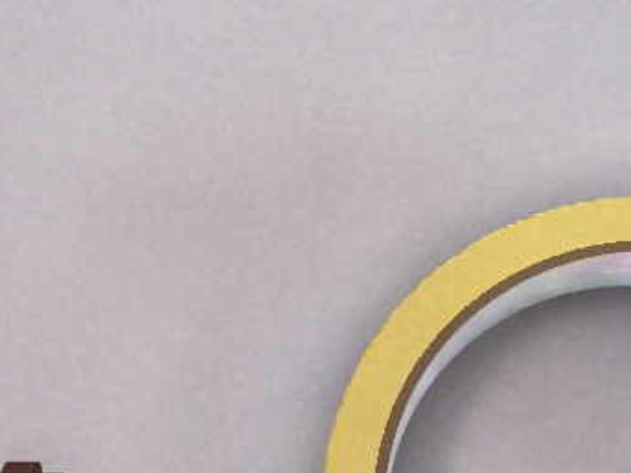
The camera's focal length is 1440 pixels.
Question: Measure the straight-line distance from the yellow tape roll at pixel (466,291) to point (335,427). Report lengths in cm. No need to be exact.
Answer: 3

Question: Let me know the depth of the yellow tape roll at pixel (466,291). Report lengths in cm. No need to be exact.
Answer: 21

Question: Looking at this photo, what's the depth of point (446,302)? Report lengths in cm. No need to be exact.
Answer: 21

